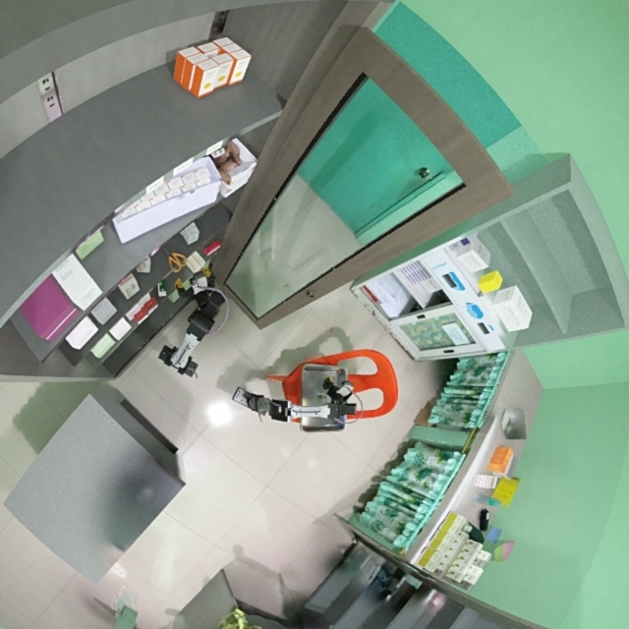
- the glass cabinet door @ (374,168) camera depth (centimetres): 67.8
- camera depth of the point at (319,363) (centimetres): 190.1
- the point at (226,120) range from camera (centimetres): 64.1
